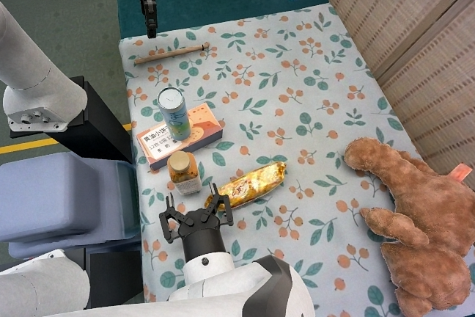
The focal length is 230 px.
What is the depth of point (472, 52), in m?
0.577
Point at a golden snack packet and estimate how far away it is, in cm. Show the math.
Pixel: (250, 188)
Edge pixels: (249, 172), (261, 196)
Apparent size = sqrt((261 - 249)^2 + (196 - 172)^2) = 27 px
Real size ≈ 6.4 cm
Depth = focal length * real size / apparent size = 230 * 6.4 / 27 = 54.5 cm
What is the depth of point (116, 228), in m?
0.755
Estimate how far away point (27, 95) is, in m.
0.555
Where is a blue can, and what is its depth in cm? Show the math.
Pixel: (177, 130)
Edge pixels: (163, 117), (186, 109)
Apparent size = sqrt((186 - 163)^2 + (117 - 109)^2) = 24 px
Real size ≈ 5.0 cm
Depth = focal length * real size / apparent size = 230 * 5.0 / 24 = 47.9 cm
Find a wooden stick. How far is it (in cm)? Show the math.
Pixel: (155, 57)
Edge pixels: (134, 62), (208, 46)
Apparent size = sqrt((208 - 134)^2 + (62 - 46)^2) = 76 px
Real size ≈ 23.4 cm
Depth = focal length * real size / apparent size = 230 * 23.4 / 76 = 70.8 cm
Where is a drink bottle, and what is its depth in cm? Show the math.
Pixel: (179, 180)
Edge pixels: (170, 178), (198, 170)
Apparent size = sqrt((198 - 170)^2 + (178 - 170)^2) = 29 px
Real size ≈ 5.7 cm
Depth = focal length * real size / apparent size = 230 * 5.7 / 29 = 45.2 cm
